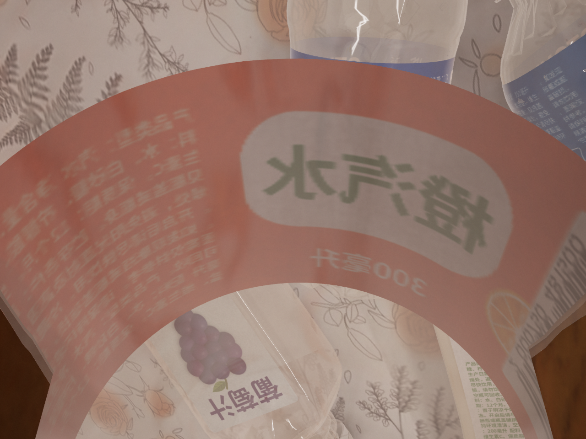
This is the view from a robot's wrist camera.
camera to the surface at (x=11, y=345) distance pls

0.062 m.

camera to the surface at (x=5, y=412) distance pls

0.061 m.

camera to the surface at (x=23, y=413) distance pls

0.065 m.

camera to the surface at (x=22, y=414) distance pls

0.065 m.

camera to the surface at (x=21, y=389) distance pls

0.065 m.

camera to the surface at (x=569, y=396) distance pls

0.063 m.

